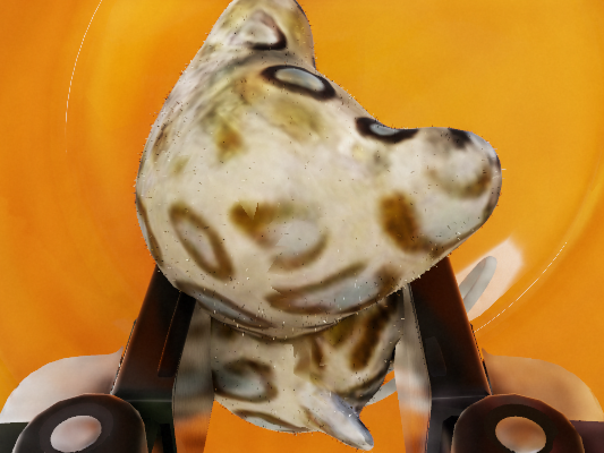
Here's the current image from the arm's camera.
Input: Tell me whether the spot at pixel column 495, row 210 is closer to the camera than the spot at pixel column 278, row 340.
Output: no
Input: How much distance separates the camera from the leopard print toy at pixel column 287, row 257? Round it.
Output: 0.08 metres
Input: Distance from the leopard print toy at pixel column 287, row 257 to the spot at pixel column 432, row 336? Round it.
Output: 0.02 metres
